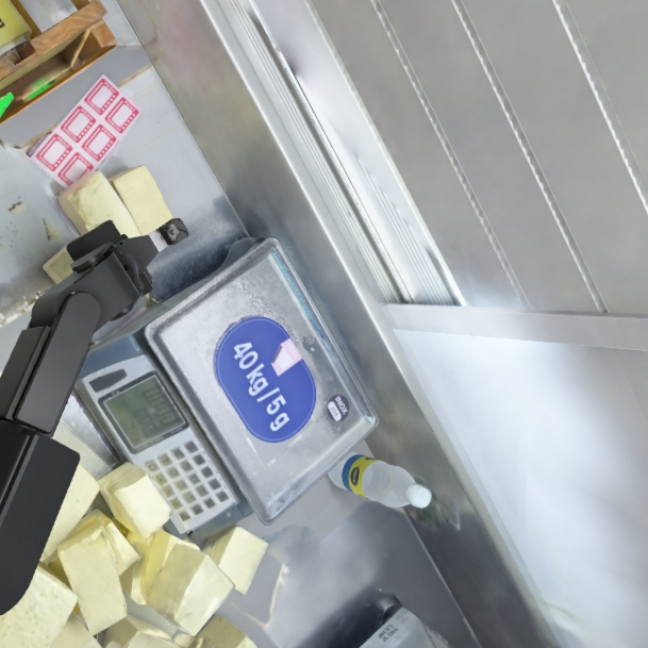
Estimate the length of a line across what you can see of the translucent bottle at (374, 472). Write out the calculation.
True size ≈ 6.2 cm
Opposite edges: (365, 497), (379, 459)
Apparent size = √((379 − 365)² + (497 − 459)²) = 40 px
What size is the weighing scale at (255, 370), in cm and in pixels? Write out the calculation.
True size ≈ 34.3 cm
Opposite edges: (207, 281), (327, 473)
Apparent size = √((327 − 207)² + (473 − 281)²) = 226 px
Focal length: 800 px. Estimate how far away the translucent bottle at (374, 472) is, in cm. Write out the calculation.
Distance from the camera = focal length × true size / apparent size = 800 × 6.2 / 40 = 124.0 cm
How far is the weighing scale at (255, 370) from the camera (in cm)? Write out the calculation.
Distance from the camera = focal length × true size / apparent size = 800 × 34.3 / 226 = 121.4 cm
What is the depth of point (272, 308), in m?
1.166
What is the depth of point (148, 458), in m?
1.144
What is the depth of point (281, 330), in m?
1.172
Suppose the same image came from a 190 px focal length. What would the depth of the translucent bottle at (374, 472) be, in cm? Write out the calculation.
Distance from the camera = focal length × true size / apparent size = 190 × 6.2 / 40 = 29.4 cm
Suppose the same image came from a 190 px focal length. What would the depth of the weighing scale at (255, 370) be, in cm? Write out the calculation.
Distance from the camera = focal length × true size / apparent size = 190 × 34.3 / 226 = 28.8 cm
